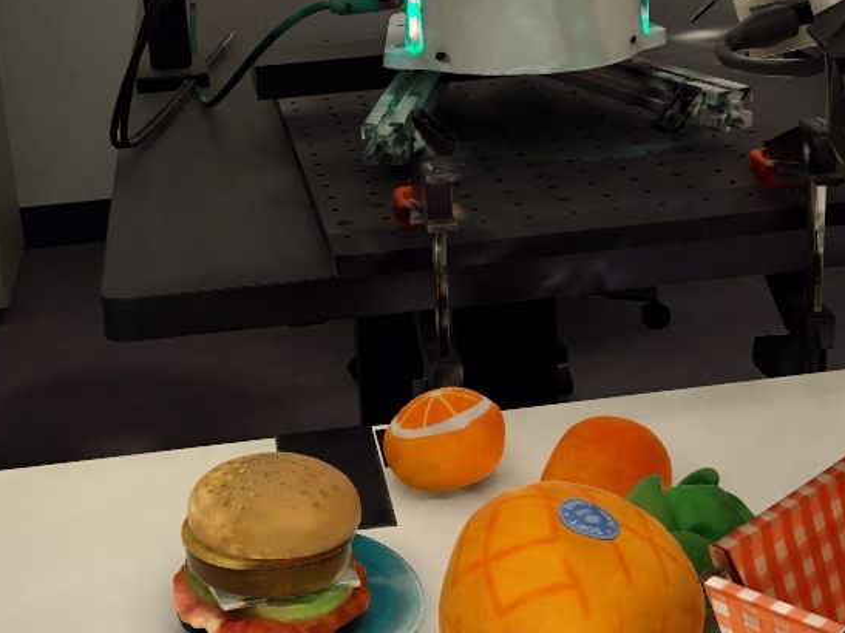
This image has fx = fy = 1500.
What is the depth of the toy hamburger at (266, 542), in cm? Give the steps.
Physical size ≈ 6.4 cm
Opposite edges: (182, 542), (350, 542)
Apparent size = 350 − 182 = 168 px
Depth = focal length × physical size / apparent size = 1500 × 6.4 / 168 = 57.1 cm
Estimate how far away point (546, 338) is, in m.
1.144
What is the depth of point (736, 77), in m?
1.172
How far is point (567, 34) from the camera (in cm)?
90.7
